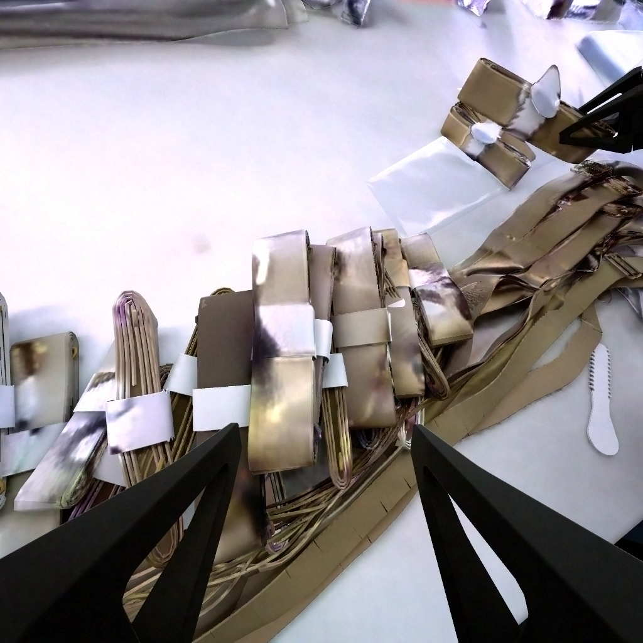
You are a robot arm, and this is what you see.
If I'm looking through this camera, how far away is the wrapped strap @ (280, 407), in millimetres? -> ~194 mm.
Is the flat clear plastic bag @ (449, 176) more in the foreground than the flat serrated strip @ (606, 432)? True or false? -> False.
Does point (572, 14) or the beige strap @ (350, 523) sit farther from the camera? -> Point (572, 14).
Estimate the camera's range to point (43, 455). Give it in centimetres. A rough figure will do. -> ~24 cm.
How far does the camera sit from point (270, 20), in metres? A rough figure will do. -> ~0.57 m.
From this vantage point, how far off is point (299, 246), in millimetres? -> ~232 mm.
